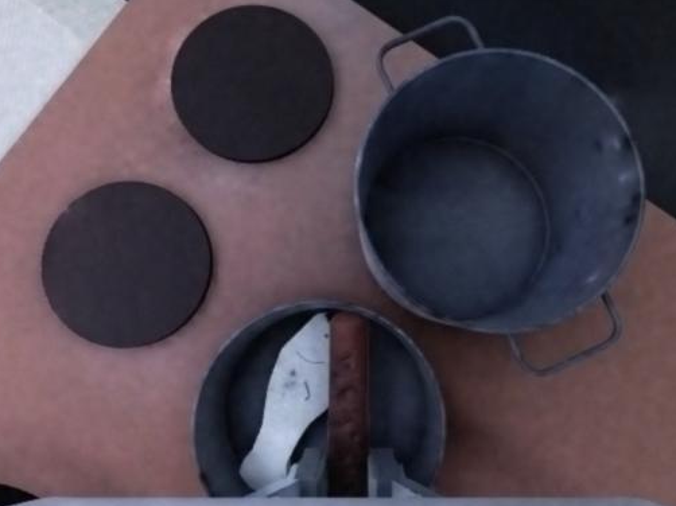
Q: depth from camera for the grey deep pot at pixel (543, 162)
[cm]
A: About 19.4 centimeters
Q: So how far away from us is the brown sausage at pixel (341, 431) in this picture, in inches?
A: About 5.8 inches
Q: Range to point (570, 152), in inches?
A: About 6.9 inches
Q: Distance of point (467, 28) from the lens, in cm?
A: About 16.2 centimeters
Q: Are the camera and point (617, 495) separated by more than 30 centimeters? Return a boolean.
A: False
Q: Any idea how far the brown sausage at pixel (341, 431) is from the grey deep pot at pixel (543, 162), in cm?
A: About 17.7 centimeters
